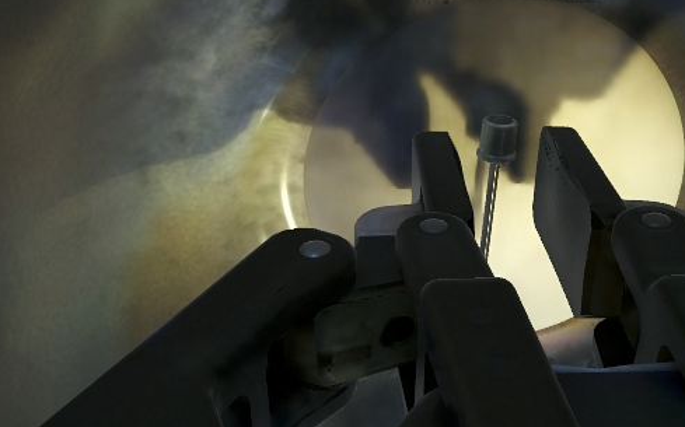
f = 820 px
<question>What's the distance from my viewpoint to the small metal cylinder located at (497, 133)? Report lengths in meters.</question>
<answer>about 0.164 m</answer>
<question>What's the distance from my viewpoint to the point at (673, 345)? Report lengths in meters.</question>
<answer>about 0.097 m</answer>
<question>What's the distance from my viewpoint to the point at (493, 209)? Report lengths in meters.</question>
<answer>about 0.175 m</answer>
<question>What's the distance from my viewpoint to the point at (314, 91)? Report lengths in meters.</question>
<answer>about 0.169 m</answer>
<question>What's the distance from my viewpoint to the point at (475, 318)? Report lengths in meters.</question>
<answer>about 0.095 m</answer>
